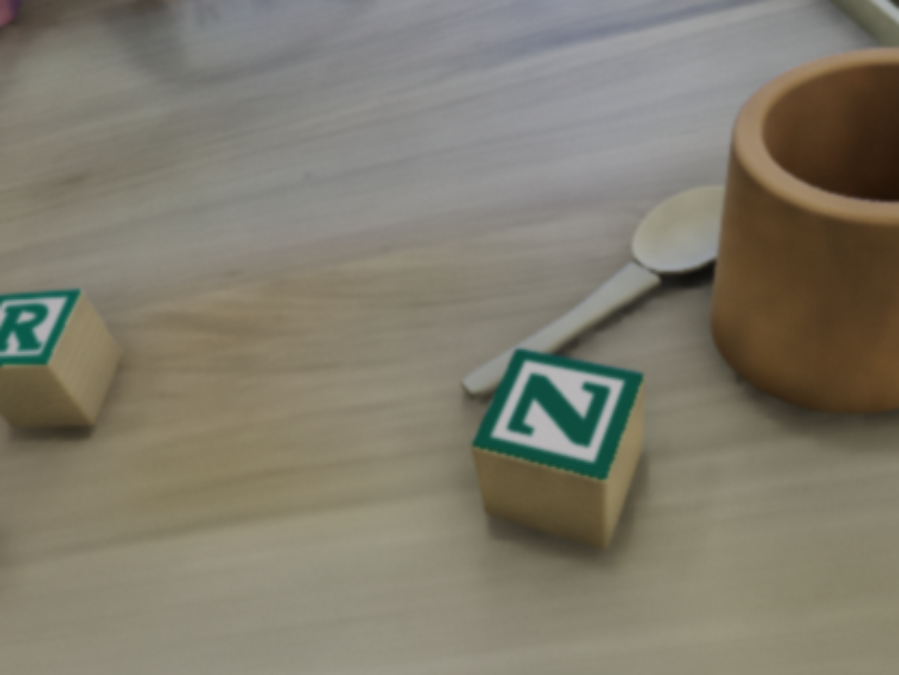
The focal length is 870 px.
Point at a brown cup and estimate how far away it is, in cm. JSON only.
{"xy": [858, 244], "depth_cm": 16.1}
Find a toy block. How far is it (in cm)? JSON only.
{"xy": [572, 446], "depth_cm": 17.6}
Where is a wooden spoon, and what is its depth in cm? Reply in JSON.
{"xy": [687, 215], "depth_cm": 24.3}
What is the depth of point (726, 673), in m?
0.17
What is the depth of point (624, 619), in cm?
18.1
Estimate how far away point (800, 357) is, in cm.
19.0
